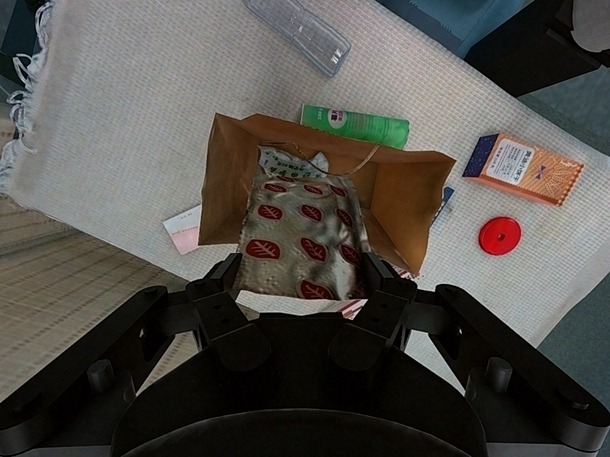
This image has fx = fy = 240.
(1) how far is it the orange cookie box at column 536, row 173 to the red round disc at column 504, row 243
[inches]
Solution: Estimated: 6.6 inches.
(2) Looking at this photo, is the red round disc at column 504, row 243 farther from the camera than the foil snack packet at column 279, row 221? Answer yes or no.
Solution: Yes.
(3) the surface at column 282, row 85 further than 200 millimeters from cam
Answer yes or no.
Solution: Yes.
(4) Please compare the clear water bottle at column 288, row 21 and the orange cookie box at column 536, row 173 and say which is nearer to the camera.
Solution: The clear water bottle is closest.
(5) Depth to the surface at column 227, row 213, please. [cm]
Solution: The surface at column 227, row 213 sits about 36.2 centimeters away.
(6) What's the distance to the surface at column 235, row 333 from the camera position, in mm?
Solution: That's 65 millimeters.
